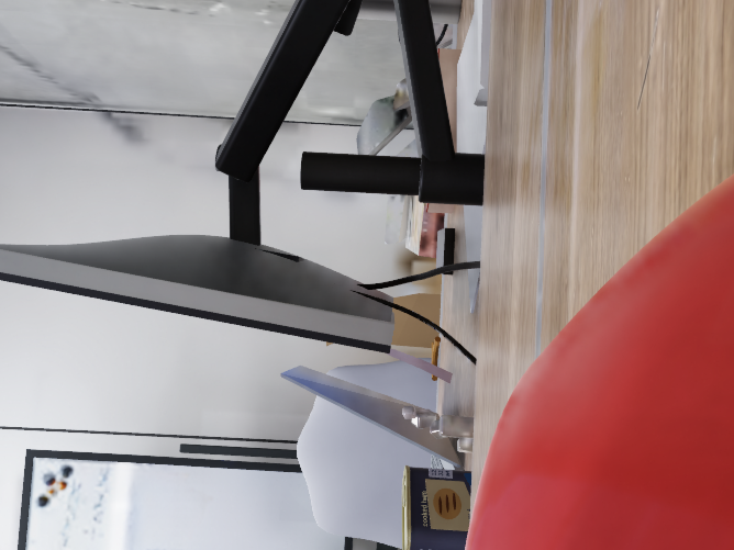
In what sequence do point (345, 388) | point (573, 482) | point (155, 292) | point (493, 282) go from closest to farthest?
point (573, 482), point (493, 282), point (155, 292), point (345, 388)

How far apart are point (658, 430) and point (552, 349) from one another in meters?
0.037

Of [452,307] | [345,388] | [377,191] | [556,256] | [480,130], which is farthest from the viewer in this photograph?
[452,307]

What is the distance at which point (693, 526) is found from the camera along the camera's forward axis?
0.076 metres

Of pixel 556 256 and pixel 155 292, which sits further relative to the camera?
pixel 155 292

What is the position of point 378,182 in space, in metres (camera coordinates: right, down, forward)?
(0.011, -0.084, 0.879)

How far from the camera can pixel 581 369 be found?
10.4cm

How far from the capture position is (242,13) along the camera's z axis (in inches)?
77.44

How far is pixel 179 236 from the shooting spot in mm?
1081

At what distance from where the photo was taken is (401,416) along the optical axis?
4.182ft

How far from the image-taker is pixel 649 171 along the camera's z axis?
35.3 cm

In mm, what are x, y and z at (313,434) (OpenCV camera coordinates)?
(-113, 338, 2022)

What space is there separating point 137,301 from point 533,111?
39.0 cm

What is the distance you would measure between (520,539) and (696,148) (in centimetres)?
23.7

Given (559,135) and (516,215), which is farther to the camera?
(516,215)

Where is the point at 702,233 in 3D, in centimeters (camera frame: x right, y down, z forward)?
(3.6, -0.4, 10.3)

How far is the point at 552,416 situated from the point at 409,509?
84.2 centimetres

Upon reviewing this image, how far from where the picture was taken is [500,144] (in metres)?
0.737

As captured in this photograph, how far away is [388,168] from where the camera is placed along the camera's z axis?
2.877 feet

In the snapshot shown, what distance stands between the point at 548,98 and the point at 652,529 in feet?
1.635

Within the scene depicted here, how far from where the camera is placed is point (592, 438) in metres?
0.093

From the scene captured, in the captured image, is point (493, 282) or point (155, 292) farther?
point (155, 292)

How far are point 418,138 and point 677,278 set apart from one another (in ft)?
2.664
